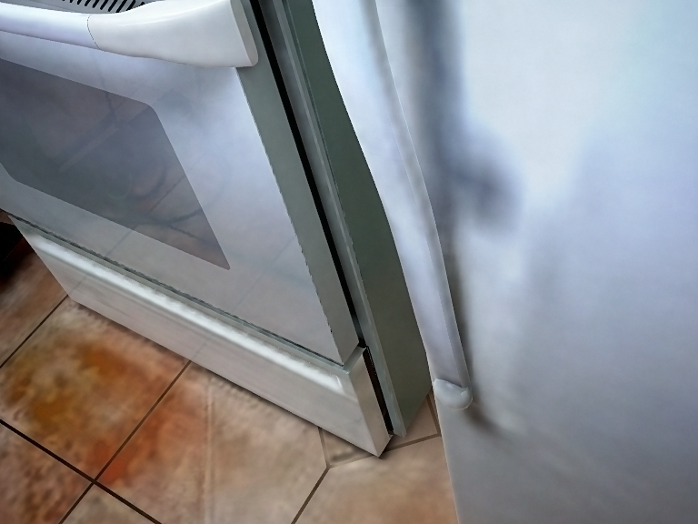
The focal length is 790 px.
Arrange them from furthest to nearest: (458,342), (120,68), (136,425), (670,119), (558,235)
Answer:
(136,425), (120,68), (458,342), (558,235), (670,119)

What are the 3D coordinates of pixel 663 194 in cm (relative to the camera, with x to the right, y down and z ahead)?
(15.0, -3.2, 37.9)

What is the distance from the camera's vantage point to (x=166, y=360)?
1.486 meters

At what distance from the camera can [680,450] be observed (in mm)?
533

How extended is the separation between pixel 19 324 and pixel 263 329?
0.751 meters

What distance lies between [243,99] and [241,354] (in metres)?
0.624

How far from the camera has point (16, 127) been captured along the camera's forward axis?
1.069 m

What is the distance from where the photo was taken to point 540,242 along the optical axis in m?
0.455

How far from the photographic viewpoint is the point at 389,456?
1.279 metres

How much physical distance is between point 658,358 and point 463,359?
0.156 meters

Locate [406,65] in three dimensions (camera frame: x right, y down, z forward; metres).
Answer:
(0.030, -0.102, 0.411)

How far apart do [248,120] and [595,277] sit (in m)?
0.394

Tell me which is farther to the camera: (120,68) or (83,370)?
(83,370)

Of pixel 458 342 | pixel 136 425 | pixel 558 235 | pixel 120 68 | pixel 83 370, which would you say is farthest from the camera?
pixel 83 370

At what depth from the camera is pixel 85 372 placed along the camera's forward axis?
150.5 centimetres

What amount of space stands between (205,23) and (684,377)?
1.474 ft

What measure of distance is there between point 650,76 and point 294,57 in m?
0.444

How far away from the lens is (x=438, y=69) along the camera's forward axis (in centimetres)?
40.0

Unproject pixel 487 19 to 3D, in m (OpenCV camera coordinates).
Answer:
(0.063, -0.110, 0.361)

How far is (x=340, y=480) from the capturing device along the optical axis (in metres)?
1.268

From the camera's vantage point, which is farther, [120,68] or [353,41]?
[120,68]

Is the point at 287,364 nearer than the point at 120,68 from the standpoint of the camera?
No

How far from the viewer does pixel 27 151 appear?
1.112m
